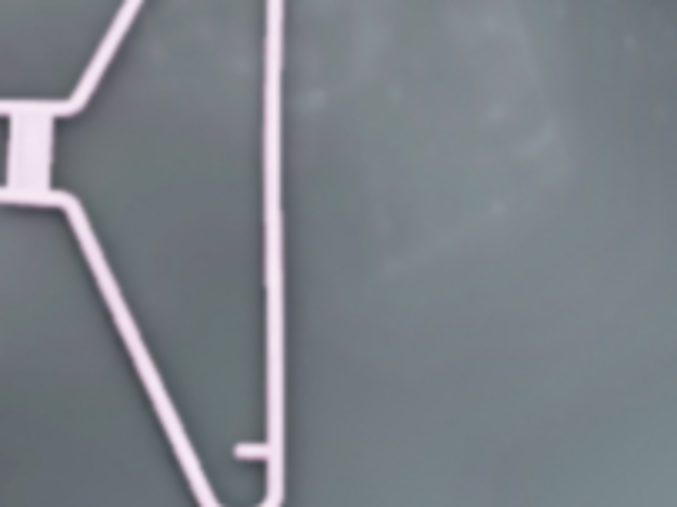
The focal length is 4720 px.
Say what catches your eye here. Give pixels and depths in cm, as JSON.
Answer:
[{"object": "pink clothes hanger", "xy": [28, 181], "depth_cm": 214.6}]

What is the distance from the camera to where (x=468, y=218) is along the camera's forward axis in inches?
84.84

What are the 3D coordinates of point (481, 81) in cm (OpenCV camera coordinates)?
(6.6, -8.0, 219.6)

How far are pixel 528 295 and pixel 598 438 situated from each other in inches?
3.12

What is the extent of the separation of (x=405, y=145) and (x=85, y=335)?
7.06 inches

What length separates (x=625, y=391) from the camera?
211.0cm

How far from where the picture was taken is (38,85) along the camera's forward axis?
2.183 m

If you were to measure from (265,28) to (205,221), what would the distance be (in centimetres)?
11.1

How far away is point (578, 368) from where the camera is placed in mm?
2115

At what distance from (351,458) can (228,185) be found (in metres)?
0.153

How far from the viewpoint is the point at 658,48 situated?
2210 mm

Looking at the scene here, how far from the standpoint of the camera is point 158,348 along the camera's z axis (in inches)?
83.08

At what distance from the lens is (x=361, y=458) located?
6.840ft

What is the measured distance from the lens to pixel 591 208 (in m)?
2.161

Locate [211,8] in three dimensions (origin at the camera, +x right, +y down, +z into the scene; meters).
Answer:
(-0.059, -0.115, 2.211)
